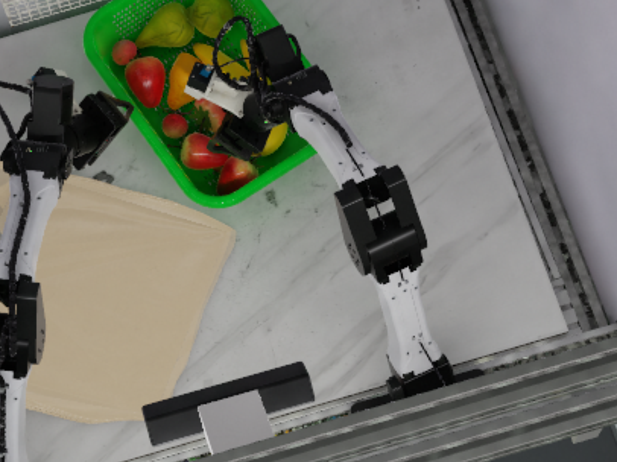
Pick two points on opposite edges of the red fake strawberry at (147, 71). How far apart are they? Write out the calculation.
Actual span ≈ 6.7 cm
Endpoints: (137, 98), (153, 57)
Apparent span = √((153 - 137)² + (98 - 57)²) = 44 px
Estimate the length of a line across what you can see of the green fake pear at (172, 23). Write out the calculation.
Actual span ≈ 7.4 cm
Endpoints: (145, 25), (192, 23)
Apparent span = √((192 - 145)² + (25 - 23)²) = 47 px
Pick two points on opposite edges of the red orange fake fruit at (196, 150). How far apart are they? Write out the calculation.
Actual span ≈ 7.0 cm
Endpoints: (182, 136), (214, 168)
Apparent span = √((214 - 182)² + (168 - 136)²) = 45 px
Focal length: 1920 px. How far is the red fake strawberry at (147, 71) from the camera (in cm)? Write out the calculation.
Distance = focal length × actual span / apparent span = 1920 × 6.7 / 44 = 292.4 cm
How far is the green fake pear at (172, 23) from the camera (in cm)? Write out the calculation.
Distance = focal length × actual span / apparent span = 1920 × 7.4 / 47 = 302.3 cm
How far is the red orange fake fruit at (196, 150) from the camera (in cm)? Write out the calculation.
Distance = focal length × actual span / apparent span = 1920 × 7.0 / 45 = 298.7 cm
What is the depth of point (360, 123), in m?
2.924
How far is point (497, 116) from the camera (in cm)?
295.4
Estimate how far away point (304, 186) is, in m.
2.898
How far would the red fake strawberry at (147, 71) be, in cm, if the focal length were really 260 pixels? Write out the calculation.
Distance = focal length × actual span / apparent span = 260 × 6.7 / 44 = 39.6 cm
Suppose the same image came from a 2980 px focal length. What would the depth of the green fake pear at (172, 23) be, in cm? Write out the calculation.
Distance = focal length × actual span / apparent span = 2980 × 7.4 / 47 = 469.2 cm
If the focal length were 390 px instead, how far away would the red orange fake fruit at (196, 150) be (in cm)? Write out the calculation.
Distance = focal length × actual span / apparent span = 390 × 7.0 / 45 = 60.7 cm
